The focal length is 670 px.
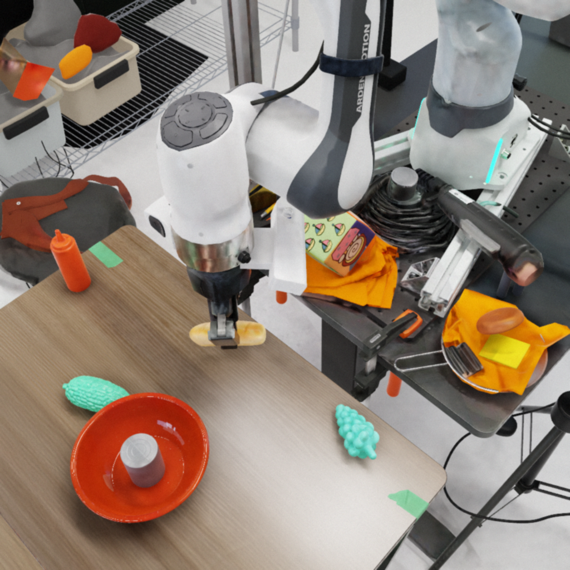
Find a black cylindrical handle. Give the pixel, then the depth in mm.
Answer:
[490,227], 935 mm

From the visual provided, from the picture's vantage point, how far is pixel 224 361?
919mm

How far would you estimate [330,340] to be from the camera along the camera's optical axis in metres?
1.171

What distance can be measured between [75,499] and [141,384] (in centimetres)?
16.6

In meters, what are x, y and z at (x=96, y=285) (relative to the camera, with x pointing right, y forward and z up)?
(-0.283, 1.008, 0.000)

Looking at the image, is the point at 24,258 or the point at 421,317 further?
the point at 24,258

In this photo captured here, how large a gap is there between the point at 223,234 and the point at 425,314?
1.231ft

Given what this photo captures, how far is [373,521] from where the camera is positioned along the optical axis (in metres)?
0.778

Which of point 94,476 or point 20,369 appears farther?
point 20,369

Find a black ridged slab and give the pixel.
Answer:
[461,359]

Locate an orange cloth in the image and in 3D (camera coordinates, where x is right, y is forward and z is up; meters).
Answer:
(453,335), at (0.223, 0.889, -0.067)

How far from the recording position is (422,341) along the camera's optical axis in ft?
3.033

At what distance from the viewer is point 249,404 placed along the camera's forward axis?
0.877 meters

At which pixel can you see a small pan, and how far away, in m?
[418,368], 0.872 m

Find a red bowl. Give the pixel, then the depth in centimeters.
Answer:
(137, 504), 79.2 centimeters

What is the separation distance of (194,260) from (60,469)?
329 mm

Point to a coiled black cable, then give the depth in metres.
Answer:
(367, 200), 1.010 metres

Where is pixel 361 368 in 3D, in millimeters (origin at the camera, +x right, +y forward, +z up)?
(136, 1191, -147)

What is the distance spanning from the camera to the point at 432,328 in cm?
93.7

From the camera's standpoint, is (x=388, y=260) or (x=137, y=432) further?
(x=388, y=260)

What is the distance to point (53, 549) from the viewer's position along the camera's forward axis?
766 millimetres

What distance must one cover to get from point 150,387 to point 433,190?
499mm

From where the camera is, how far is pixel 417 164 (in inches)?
41.34
